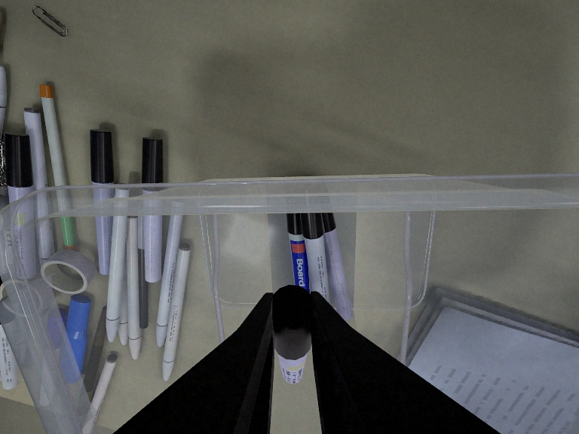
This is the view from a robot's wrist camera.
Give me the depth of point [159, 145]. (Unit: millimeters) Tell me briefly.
Approximately 256 millimeters.
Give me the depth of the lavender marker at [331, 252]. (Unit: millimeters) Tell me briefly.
Approximately 266 millimeters.
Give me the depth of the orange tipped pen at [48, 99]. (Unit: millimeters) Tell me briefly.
Approximately 254 millimeters.
